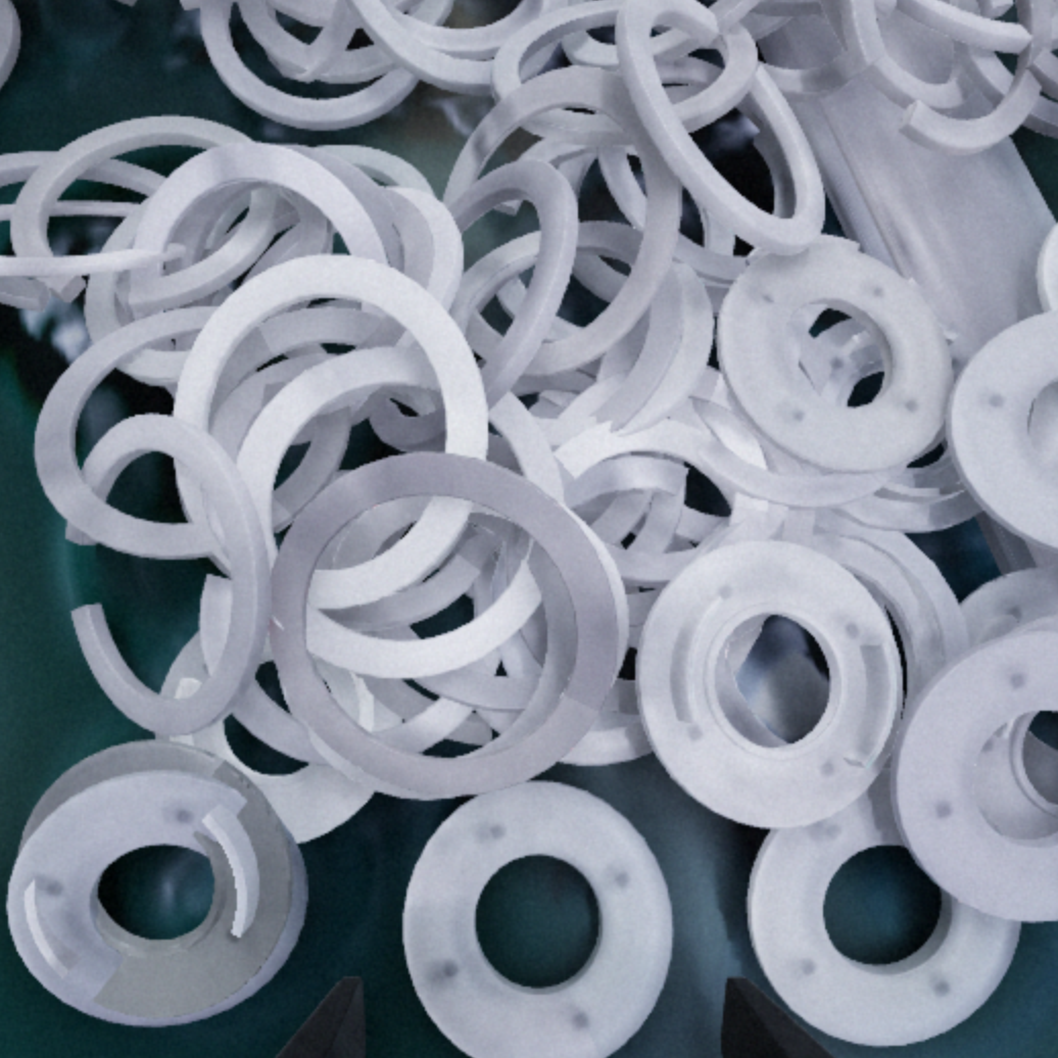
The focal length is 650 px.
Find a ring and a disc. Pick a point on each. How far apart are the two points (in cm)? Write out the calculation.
Ring: at (335, 722), depth ≈ 9.9 cm
Disc: at (444, 891), depth ≈ 11.1 cm
Offset across the image ≈ 3.5 cm
Depth offset = 11.1 - 9.9 = 1.2 cm
Total distance = √(offset across the image² + depth offset²) = √(3.5² + 1.2²) = 3.7 cm
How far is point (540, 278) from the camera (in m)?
0.093
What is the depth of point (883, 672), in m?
0.104
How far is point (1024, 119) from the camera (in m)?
0.133
